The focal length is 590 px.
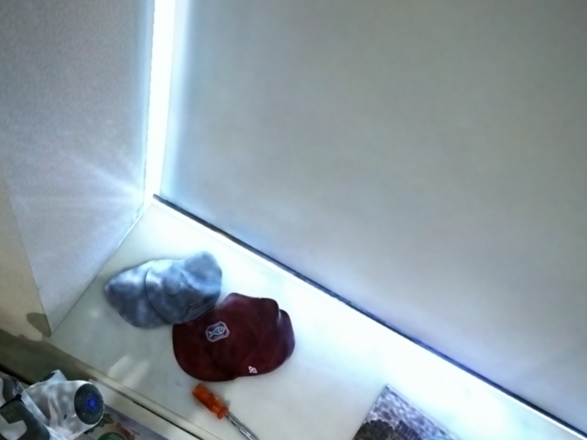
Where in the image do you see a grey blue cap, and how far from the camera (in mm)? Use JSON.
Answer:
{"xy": [144, 304], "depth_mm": 1317}

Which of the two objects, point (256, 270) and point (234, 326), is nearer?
point (234, 326)

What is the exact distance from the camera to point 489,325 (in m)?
1.239

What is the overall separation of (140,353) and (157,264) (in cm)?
20.3

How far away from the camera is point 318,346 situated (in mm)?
1393

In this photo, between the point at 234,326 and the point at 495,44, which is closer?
the point at 495,44

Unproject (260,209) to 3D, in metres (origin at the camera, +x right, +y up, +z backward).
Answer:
(-0.072, 0.024, -1.299)

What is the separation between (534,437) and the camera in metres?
1.410

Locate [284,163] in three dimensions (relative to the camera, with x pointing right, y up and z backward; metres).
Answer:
(-0.017, 0.108, -1.142)

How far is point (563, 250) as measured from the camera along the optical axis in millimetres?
982

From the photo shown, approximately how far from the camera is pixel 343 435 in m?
1.302

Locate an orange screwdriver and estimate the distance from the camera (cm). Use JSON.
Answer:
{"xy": [220, 411], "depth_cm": 123.9}

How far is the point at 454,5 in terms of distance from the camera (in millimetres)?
743

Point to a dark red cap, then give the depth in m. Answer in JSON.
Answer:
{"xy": [200, 342], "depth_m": 1.310}

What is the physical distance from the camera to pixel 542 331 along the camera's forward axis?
3.850ft

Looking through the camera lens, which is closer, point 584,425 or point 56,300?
point 56,300

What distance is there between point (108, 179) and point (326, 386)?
66.8 centimetres

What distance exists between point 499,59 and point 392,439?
891mm

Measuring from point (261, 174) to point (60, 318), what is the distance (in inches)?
21.00

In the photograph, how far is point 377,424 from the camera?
1.329 metres
